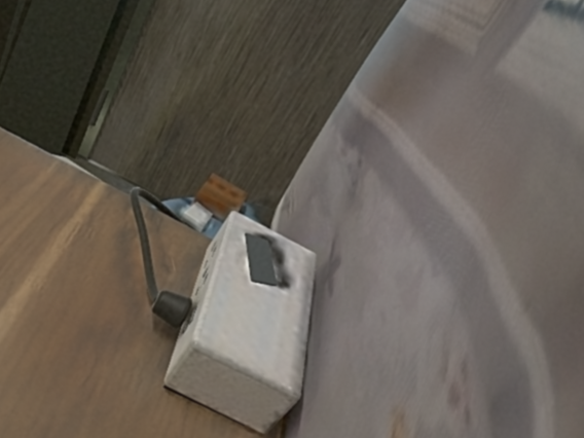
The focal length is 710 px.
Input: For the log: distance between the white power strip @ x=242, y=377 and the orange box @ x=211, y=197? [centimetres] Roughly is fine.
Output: 102cm
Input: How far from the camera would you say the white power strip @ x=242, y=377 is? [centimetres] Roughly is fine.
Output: 40cm
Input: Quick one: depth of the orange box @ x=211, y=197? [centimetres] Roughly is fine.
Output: 141cm
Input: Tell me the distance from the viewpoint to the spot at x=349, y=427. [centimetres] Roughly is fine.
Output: 37cm
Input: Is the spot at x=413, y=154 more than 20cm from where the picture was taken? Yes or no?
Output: Yes
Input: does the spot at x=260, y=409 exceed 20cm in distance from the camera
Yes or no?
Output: Yes
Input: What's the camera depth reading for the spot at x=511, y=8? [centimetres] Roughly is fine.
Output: 43cm
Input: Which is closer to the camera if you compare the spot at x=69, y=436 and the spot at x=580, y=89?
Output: The spot at x=580, y=89
